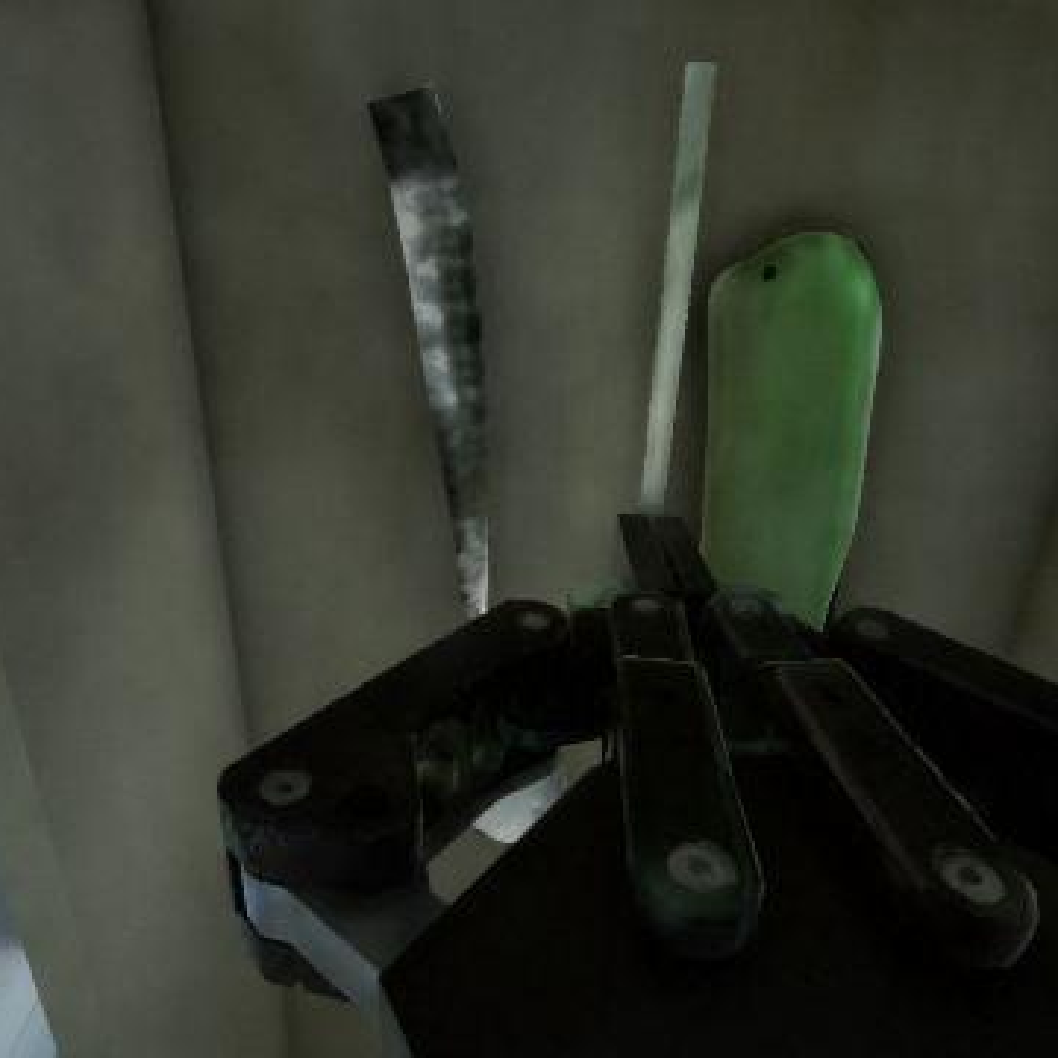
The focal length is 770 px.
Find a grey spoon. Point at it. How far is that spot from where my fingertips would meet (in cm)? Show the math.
Where the fingertips would meet: pixel (644, 558), depth ≈ 17.2 cm
Grey spoon: pixel (398, 130), depth ≈ 15.2 cm
Ahead = object depth - fingertip depth = 15.2 - 17.2 = -2.0 cm
Right of the fingertips ≈ -5.2 cm
Down from the fingertips ≈ -8.5 cm
Straight-line distance = √(ahead² + right² + down²) = √((-2.0)² + (-5.2)² + (-8.5)²) = 10.2 cm
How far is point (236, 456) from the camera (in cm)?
20.9
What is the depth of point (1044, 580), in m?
0.220
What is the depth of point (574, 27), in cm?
17.1
